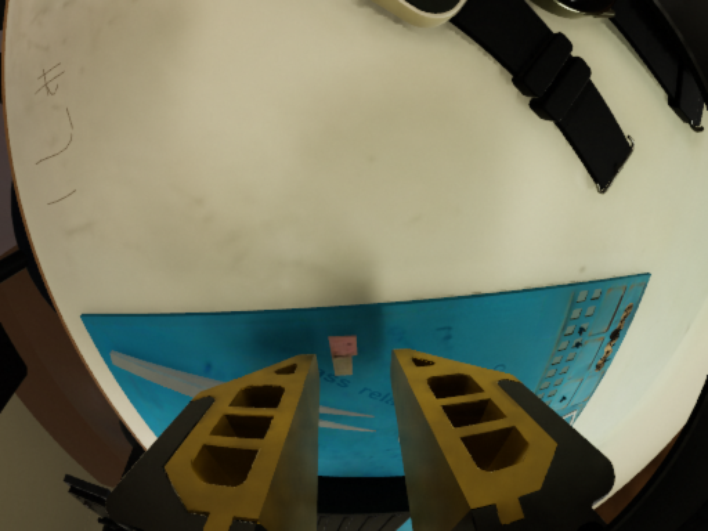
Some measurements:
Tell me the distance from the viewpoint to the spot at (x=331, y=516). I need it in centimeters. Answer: 13.0 centimeters
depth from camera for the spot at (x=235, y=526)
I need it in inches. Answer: 1.2 inches
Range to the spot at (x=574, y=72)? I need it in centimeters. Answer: 6.0 centimeters
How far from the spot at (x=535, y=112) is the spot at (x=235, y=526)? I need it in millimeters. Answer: 110 millimeters
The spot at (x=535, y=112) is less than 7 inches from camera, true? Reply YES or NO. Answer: YES
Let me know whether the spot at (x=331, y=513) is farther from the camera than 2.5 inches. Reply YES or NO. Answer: YES
